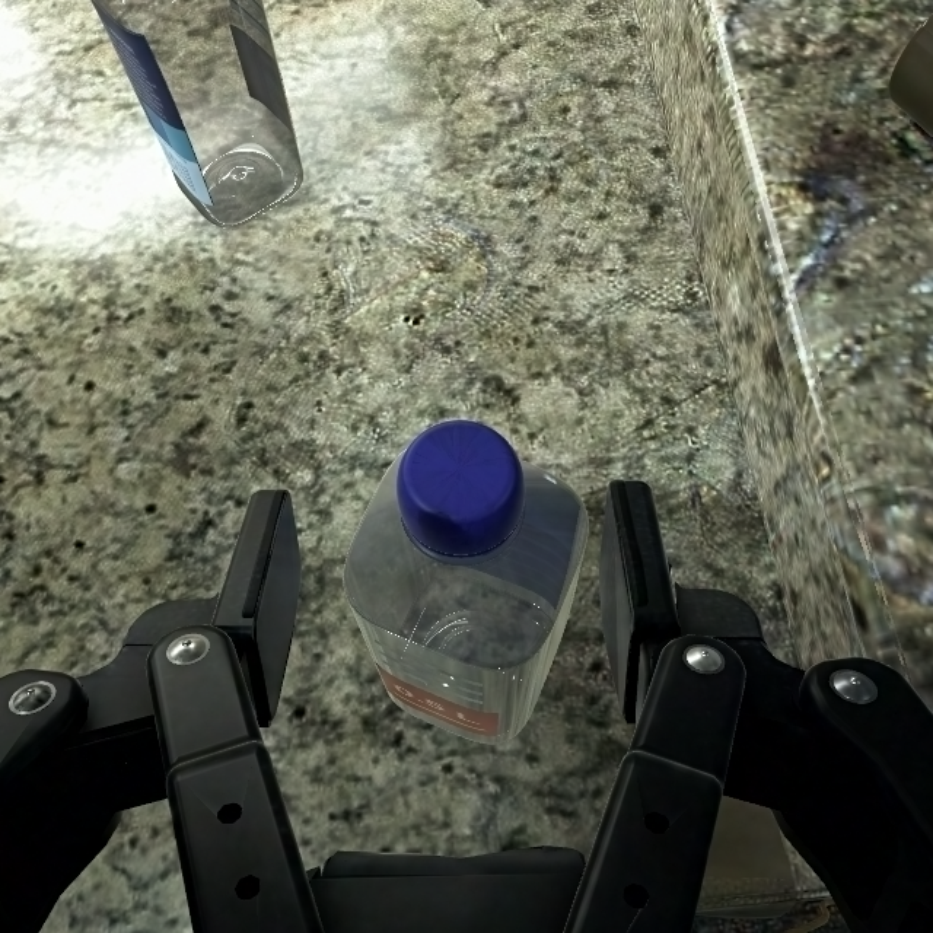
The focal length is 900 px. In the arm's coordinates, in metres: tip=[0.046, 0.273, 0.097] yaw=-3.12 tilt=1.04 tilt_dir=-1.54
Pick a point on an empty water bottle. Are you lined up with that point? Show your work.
Empty water bottle: pixel (222, 91)
Spot straight below the gripper: (460, 623)
Error right in the image ~ -0.106 m
Error up in the image ~ 0.258 m
Image right, in the arm's axes = (cos(yaw), sin(yaw)) = (cos(-3.12), sin(-3.12)) = (-1.000, -0.022)
Image up, in the arm's axes = (-sin(yaw), cos(yaw)) = (0.022, -1.000)
Move = error right * image right + error up * image up = -0.106 * (-1.000, -0.022) + 0.258 * (0.022, -1.000) = (0.112, -0.256) m
New position = tip + move = (0.046, 0.273) + (0.112, -0.256) = (0.158, 0.017) m
Distance to move = sqrt(0.112**2 + (-0.256)**2) = 0.279 m
Lined up (within 0.02 m)? 0.279 >= 0.02, so no
